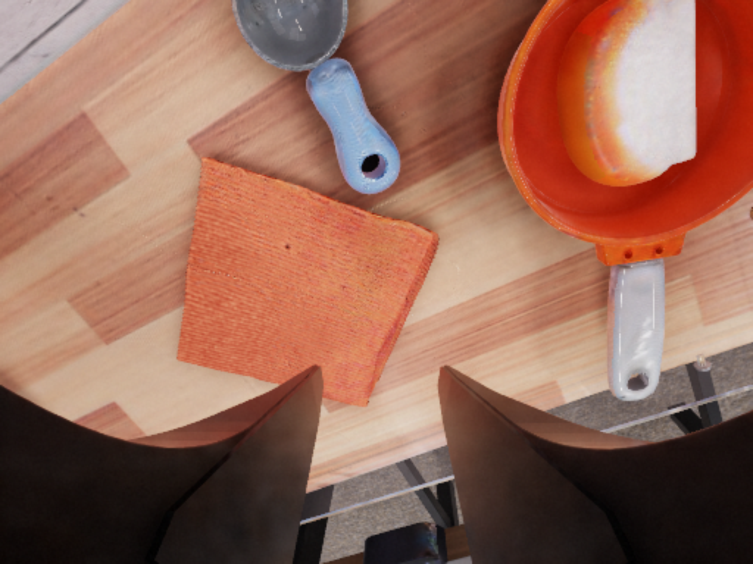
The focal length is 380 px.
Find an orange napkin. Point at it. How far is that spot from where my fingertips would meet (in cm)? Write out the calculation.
Where the fingertips would meet: pixel (380, 374), depth: about 13.2 cm
Orange napkin: pixel (274, 250), depth: about 17.1 cm
Ahead = object depth - fingertip depth = 17.1 - 13.2 = 3.9 cm
Right of the fingertips: about -4.7 cm
Down from the fingertips: about -4.6 cm
Total distance = sqrt(ahead^2 + right^2 + down^2) = sqrt(3.9^2 + (-4.7)^2 + (-4.6)^2) = 7.6 cm
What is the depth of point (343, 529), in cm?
106.2
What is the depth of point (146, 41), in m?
0.146
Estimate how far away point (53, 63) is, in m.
0.151
